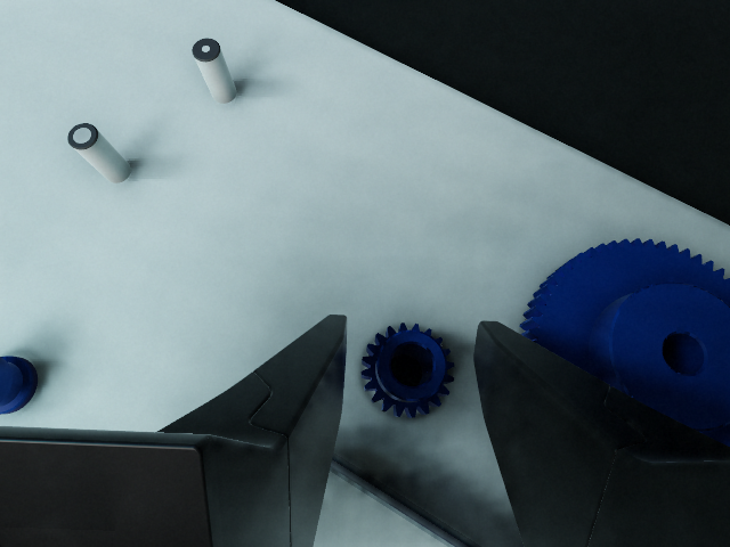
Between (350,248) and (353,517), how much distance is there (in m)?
0.07

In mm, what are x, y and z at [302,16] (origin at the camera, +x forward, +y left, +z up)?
(158, 20, 84)

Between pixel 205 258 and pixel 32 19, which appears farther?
pixel 32 19

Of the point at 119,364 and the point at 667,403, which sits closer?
the point at 667,403

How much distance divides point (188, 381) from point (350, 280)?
5.0 centimetres

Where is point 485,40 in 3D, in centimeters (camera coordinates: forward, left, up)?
(16.4, -4.1, 7.9)

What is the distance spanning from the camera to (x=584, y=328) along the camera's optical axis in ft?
0.39

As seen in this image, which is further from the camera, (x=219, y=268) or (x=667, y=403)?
(x=219, y=268)

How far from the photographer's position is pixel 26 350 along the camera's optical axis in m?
0.13

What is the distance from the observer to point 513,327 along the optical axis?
13.0 centimetres

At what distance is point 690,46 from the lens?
0.16 metres

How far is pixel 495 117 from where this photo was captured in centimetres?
14.8

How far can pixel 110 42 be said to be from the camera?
15.5 cm

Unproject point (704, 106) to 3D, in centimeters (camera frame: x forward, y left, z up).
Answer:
(15.7, -11.0, 5.4)

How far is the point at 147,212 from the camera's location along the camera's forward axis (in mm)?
138

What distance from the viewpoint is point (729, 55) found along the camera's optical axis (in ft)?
0.54

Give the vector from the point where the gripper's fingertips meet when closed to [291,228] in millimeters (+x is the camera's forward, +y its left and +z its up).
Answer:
(28, 31, 28)

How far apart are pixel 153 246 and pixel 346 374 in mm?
65

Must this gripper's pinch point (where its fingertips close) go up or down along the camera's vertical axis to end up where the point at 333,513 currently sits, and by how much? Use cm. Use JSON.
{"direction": "down", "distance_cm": 3.7}

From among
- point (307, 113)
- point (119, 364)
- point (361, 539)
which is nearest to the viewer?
point (361, 539)

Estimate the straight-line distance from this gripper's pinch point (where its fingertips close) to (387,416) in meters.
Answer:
0.03

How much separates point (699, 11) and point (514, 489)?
178mm

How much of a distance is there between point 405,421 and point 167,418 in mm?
60

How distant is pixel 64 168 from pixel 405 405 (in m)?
0.12

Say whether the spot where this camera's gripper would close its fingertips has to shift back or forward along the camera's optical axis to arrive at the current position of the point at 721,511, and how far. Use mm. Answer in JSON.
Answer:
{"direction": "back", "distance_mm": 67}

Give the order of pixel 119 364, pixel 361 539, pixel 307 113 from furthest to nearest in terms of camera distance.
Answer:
1. pixel 307 113
2. pixel 119 364
3. pixel 361 539

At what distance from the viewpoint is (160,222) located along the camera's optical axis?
5.41 inches
